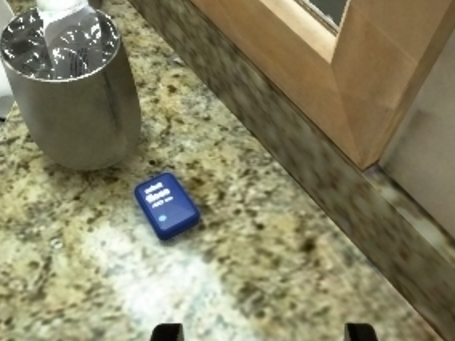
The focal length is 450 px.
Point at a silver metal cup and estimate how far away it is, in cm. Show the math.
Location: (95, 119)
Opposite edges: (17, 104), (129, 67)
Size in pixels = sqrt((129 - 17)**2 + (104 - 67)**2) = 118 px
Real size ~ 8.1 cm
Depth = focal length * real size / size in pixels = 450 * 8.1 / 118 = 30.9 cm
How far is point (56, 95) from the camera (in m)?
0.299
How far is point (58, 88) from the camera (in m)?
0.295
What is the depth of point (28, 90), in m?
0.299
